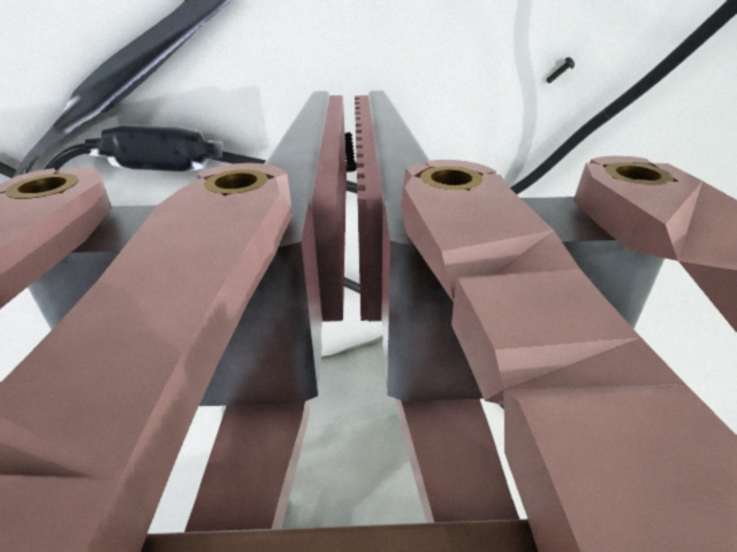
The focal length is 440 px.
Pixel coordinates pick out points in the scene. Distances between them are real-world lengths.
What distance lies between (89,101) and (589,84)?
161 millimetres

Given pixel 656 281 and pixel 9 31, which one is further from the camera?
pixel 656 281

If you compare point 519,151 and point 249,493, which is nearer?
point 249,493

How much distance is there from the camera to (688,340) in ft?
0.70

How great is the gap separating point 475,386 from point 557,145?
134 mm

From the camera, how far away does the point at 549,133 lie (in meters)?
0.16

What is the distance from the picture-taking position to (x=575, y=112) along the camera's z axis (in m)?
0.15

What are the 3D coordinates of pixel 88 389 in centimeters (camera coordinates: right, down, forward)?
(-1.4, 0.5, 2.1)

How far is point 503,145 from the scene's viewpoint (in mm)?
158

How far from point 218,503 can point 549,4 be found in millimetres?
156

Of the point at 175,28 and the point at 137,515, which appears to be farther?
the point at 175,28

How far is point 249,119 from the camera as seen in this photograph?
150mm

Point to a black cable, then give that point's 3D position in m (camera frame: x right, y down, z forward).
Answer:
(152, 148), at (-0.070, -0.041, 0.144)

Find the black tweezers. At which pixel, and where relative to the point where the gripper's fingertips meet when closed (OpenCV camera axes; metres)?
[133,63], offset (-0.067, -0.033, 0.031)

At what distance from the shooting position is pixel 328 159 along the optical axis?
0.211ft

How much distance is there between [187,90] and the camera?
0.14 m

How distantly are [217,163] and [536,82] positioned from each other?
0.372 ft

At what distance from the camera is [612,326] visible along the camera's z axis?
0.081 feet

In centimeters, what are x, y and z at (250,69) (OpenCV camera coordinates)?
(-3.8, -6.7, 14.2)
